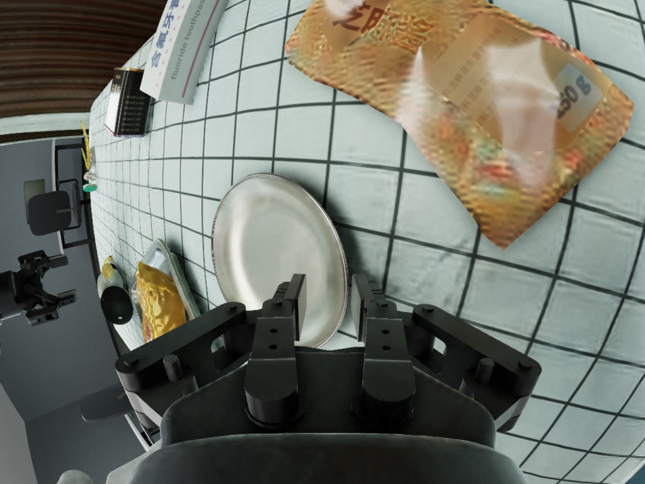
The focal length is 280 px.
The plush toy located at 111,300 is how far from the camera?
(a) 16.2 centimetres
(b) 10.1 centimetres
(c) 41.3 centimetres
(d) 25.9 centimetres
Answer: c
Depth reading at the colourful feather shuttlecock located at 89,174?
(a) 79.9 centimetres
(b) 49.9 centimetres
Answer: b
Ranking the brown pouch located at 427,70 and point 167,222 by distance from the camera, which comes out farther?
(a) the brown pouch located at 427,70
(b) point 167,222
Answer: b
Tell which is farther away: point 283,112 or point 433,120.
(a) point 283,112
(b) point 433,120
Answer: a
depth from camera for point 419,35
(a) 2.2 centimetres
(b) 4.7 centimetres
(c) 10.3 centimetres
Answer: c
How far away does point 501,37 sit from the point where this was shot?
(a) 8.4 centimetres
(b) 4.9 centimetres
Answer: a
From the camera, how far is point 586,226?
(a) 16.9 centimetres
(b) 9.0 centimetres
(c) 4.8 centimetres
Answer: b
